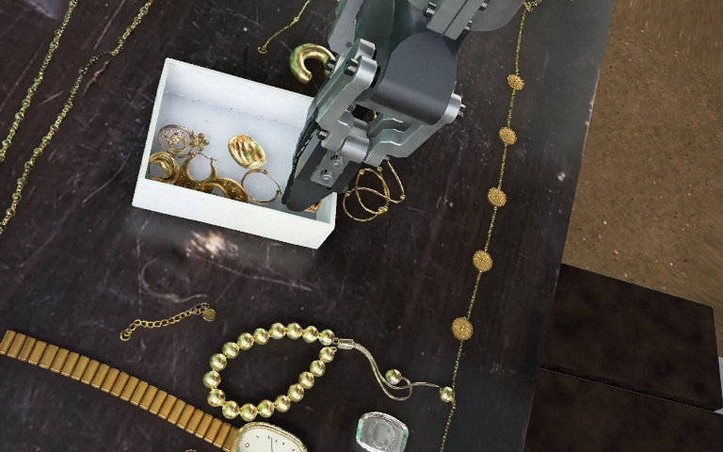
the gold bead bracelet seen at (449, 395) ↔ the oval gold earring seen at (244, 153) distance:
14.4 cm.
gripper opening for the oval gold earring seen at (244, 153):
2.0 cm.
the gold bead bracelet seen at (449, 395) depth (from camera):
36.5 cm.
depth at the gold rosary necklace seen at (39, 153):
35.1 cm.
